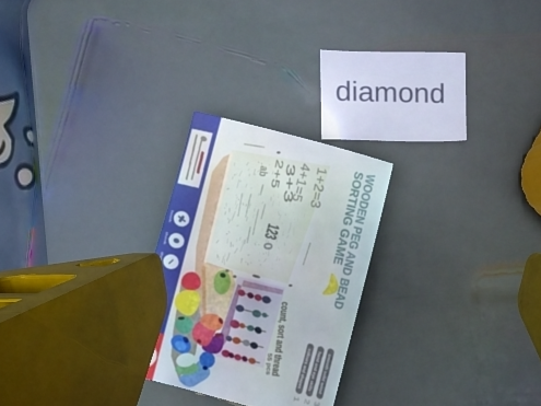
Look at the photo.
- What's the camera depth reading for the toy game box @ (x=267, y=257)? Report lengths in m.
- ~0.324 meters.
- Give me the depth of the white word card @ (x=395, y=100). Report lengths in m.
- ~0.343 meters.
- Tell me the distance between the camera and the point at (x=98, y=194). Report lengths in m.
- ~0.369 meters.
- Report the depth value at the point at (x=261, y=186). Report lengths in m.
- ~0.323 meters.
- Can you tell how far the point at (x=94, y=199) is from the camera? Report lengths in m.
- ~0.369 meters.
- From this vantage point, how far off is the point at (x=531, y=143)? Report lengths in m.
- ~0.335 meters.
